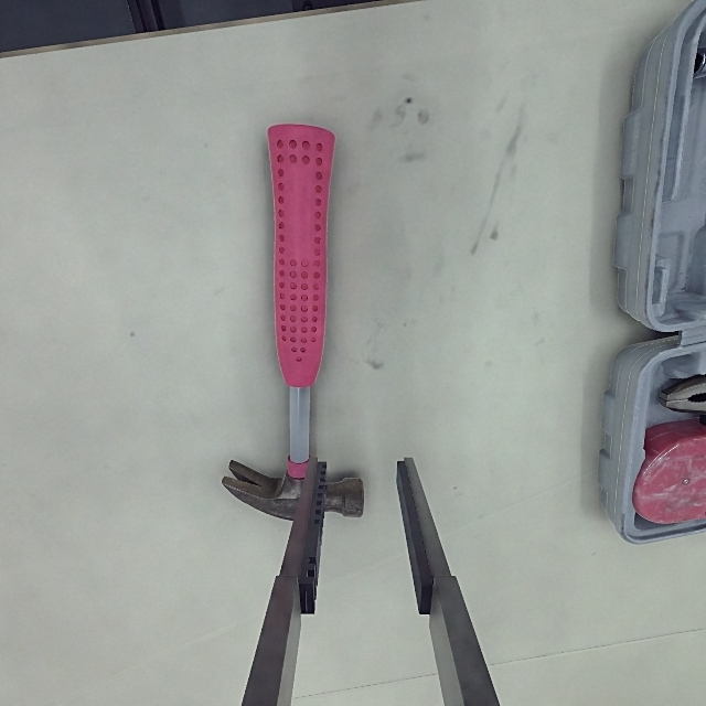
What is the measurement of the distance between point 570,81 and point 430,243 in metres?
0.081

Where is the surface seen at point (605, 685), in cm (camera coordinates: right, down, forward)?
(20.4, 26.9, 27.7)

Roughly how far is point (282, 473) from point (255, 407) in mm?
43

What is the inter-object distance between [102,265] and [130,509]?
0.133 meters

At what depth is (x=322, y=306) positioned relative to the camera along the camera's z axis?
5.76 inches

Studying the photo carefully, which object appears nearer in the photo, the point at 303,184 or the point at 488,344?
the point at 303,184

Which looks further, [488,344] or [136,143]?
[488,344]

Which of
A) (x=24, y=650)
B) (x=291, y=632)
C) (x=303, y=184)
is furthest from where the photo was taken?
(x=24, y=650)

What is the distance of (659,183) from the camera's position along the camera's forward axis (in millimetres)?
131

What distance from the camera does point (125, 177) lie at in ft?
0.451

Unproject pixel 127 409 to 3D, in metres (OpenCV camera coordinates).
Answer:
(-0.113, 0.028, 0.171)

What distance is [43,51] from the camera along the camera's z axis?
123 millimetres

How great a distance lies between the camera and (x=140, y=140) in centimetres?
13.4

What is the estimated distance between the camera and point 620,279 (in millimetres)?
161

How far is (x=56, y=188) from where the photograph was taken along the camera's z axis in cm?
13.7

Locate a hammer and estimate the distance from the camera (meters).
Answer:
(307,185), 0.127 meters

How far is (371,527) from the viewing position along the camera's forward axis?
0.677 feet

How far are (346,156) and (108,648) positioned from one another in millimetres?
329
